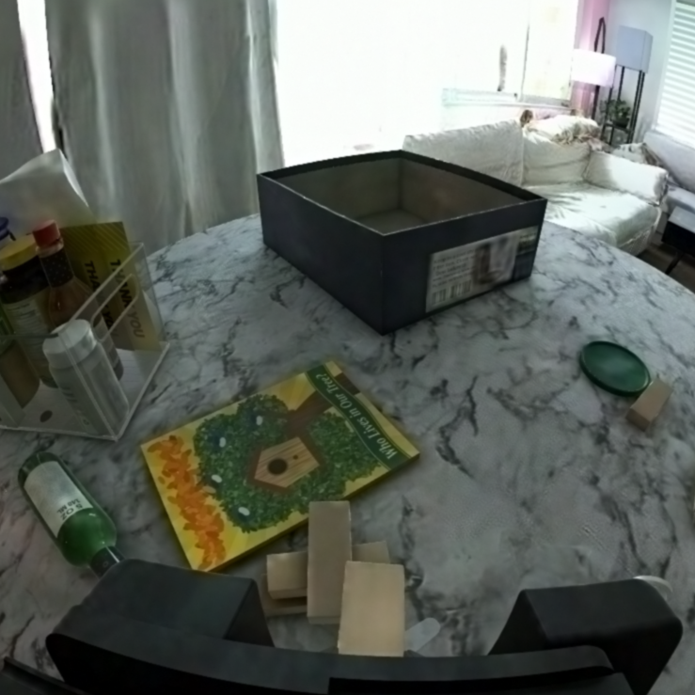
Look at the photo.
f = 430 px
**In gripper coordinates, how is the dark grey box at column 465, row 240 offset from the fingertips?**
Right by 94 millimetres / up by 173 millimetres / forward by 364 millimetres.

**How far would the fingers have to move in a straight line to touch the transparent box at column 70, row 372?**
About 299 millimetres.

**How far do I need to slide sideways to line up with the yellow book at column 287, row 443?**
Left by 71 millimetres.

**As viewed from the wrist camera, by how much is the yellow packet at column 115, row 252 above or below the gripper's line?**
Up by 167 millimetres.

